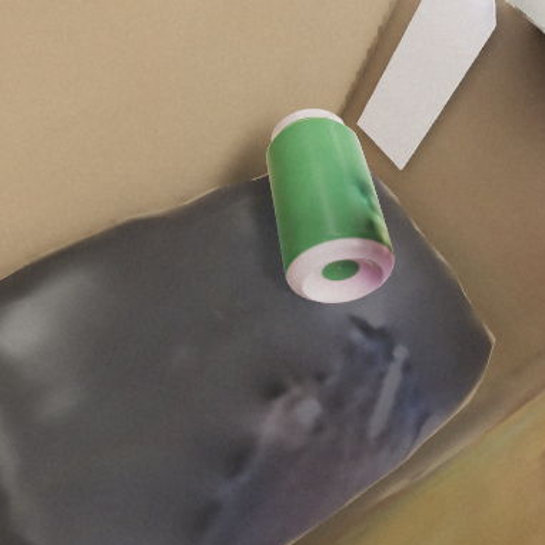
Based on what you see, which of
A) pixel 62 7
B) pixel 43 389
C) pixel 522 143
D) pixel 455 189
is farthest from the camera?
pixel 455 189

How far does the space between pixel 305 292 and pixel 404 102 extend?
0.184 m

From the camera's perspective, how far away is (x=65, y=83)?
0.238 metres

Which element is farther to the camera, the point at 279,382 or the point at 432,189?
the point at 432,189

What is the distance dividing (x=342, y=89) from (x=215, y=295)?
22.5cm

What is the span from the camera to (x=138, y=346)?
0.910 ft

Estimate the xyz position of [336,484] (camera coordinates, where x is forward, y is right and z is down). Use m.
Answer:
(0.272, 0.038, 0.116)

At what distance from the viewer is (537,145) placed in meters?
0.322

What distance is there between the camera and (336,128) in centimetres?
32.9

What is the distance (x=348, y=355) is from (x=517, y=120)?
0.201m

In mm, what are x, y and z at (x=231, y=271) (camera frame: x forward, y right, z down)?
(320, -25, -1)

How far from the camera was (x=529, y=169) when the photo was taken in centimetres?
33.4

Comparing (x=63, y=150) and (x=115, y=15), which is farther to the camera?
(x=63, y=150)

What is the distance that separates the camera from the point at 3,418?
236 millimetres

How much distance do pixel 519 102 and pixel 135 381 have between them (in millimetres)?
305

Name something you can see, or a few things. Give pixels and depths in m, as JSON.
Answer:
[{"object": "green can", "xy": [346, 212], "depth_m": 0.288}, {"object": "black bag", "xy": [72, 402], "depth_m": 0.248}]

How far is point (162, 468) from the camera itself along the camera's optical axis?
0.808 feet

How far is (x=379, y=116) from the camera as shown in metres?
0.411
